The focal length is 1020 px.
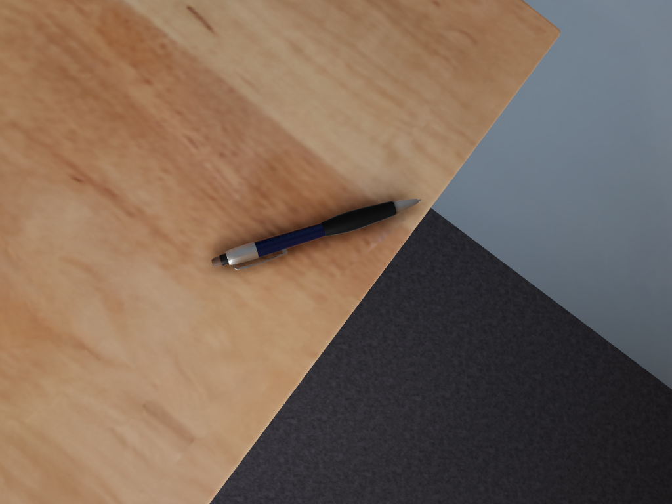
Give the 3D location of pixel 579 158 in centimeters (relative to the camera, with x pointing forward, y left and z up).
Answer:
(106.0, -25.3, 9.7)

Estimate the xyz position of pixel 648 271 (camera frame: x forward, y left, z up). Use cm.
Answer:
(118.0, -36.1, -2.2)

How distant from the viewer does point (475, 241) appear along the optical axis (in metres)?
1.46

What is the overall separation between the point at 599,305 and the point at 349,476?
404 millimetres

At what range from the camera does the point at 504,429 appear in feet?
4.61

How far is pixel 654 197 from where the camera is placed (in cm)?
102.8

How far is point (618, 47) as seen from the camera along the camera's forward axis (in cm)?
85.8

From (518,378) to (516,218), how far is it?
0.26m

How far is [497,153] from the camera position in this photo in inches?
46.21

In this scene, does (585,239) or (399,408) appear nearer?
(585,239)

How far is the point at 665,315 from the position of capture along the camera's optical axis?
1.25m

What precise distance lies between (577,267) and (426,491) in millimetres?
363

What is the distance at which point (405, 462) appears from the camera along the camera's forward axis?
4.523 feet

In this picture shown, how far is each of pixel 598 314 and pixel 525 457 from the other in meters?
0.22

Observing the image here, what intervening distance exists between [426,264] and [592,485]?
381 millimetres

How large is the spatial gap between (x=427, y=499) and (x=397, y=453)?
0.239 ft

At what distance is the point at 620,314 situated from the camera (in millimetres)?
1338

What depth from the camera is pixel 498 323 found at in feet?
4.71

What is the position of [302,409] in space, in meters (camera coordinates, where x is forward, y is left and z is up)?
(1.375, 0.045, -0.213)

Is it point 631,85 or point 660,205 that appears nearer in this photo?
point 631,85

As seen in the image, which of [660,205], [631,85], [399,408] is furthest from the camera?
[399,408]

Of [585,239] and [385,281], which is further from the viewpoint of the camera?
[385,281]

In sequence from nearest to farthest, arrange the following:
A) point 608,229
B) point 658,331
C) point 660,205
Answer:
point 660,205
point 608,229
point 658,331
